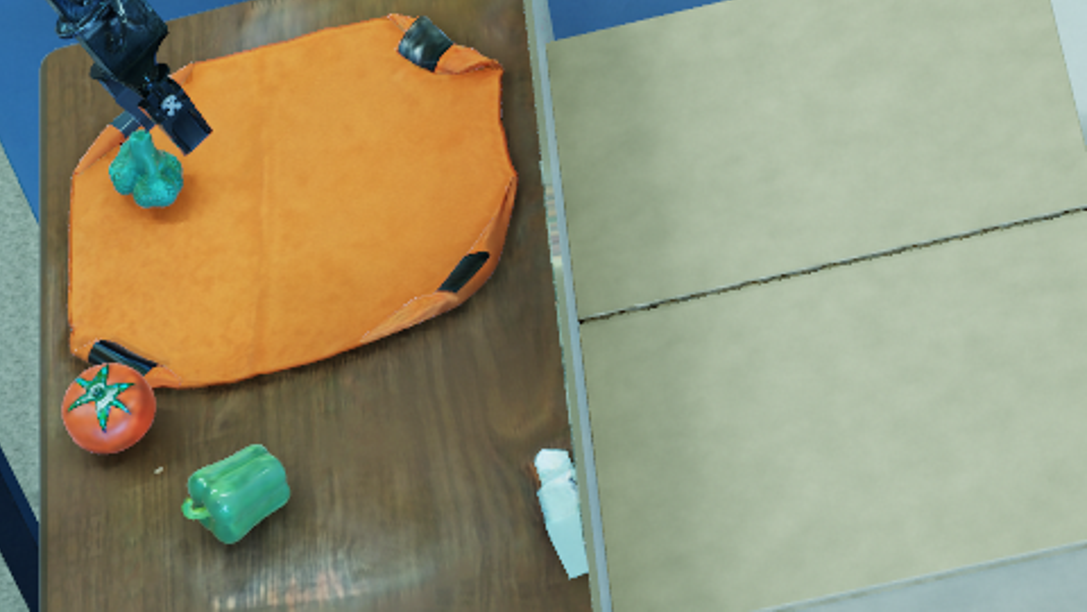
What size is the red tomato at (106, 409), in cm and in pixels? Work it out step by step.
Actual size: about 5.8 cm
Endpoints: (75, 441), (140, 376)
Size in the image = sqrt((140 - 75)^2 + (441 - 376)^2) = 92 px
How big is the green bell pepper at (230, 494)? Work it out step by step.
Actual size: about 5.9 cm
Endpoints: (199, 520), (275, 459)
Size in the image = sqrt((275 - 199)^2 + (520 - 459)^2) = 97 px
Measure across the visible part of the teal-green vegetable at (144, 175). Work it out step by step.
Actual size: about 3.9 cm
Endpoints: (127, 194), (166, 151)
Size in the image = sqrt((166 - 127)^2 + (194 - 151)^2) = 58 px
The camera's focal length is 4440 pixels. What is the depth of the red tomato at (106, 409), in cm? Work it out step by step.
Distance = focal length * actual size / size in the image = 4440 * 5.8 / 92 = 279.9 cm
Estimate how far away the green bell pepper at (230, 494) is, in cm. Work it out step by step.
Distance = focal length * actual size / size in the image = 4440 * 5.9 / 97 = 270.1 cm
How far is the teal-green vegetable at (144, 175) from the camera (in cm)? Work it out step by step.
Distance = focal length * actual size / size in the image = 4440 * 3.9 / 58 = 298.6 cm
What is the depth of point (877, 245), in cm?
268.5
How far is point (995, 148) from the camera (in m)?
2.715
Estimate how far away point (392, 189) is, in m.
2.908
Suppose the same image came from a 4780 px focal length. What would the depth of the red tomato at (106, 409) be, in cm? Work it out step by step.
Distance = focal length * actual size / size in the image = 4780 * 5.8 / 92 = 301.3 cm
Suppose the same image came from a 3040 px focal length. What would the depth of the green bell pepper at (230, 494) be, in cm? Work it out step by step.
Distance = focal length * actual size / size in the image = 3040 * 5.9 / 97 = 184.9 cm
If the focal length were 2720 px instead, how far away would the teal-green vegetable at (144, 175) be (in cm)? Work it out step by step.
Distance = focal length * actual size / size in the image = 2720 * 3.9 / 58 = 182.9 cm
